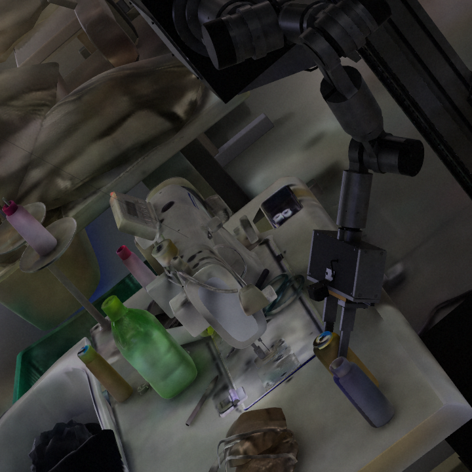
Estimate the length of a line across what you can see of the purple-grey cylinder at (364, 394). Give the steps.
Physical span: about 12.0 cm
Edge pixels: (334, 359), (388, 422)
Span in the image = sqrt((388 - 334)^2 + (422 - 359)^2) = 83 px
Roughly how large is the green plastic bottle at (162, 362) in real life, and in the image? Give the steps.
Physical span: about 17.2 cm
Edge pixels: (121, 316), (185, 388)
Span in the image = sqrt((185 - 121)^2 + (388 - 316)^2) = 96 px
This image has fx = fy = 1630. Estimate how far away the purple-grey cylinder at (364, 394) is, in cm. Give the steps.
Depth = focal length * physical span / span in the image = 1630 * 12.0 / 83 = 235.7 cm
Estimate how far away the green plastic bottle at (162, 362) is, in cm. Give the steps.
Depth = focal length * physical span / span in the image = 1630 * 17.2 / 96 = 292.0 cm
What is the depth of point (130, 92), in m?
3.907
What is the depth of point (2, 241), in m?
3.063
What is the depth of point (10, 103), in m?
4.211
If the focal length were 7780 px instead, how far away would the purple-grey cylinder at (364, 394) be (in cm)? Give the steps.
Depth = focal length * physical span / span in the image = 7780 * 12.0 / 83 = 1124.8 cm
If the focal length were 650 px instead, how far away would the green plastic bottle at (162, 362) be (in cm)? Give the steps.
Depth = focal length * physical span / span in the image = 650 * 17.2 / 96 = 116.5 cm
